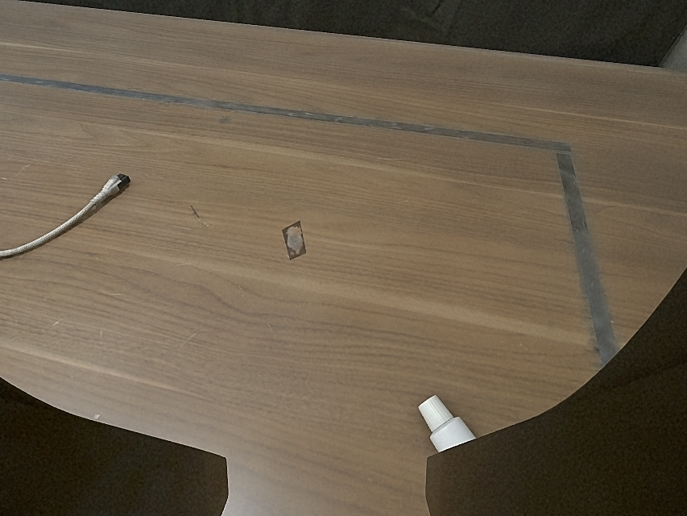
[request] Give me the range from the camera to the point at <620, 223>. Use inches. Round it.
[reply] The camera is 15 inches from the point at <620, 223>.
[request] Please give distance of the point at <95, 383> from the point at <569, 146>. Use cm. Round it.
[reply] ~54 centimetres
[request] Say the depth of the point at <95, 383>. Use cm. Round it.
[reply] It's roughly 28 centimetres from the lens.
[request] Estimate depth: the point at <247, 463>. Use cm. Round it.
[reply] It's about 24 centimetres away.
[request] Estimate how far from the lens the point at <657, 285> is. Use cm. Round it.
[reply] About 33 centimetres from the camera.
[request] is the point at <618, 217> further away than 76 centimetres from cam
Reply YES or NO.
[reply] NO
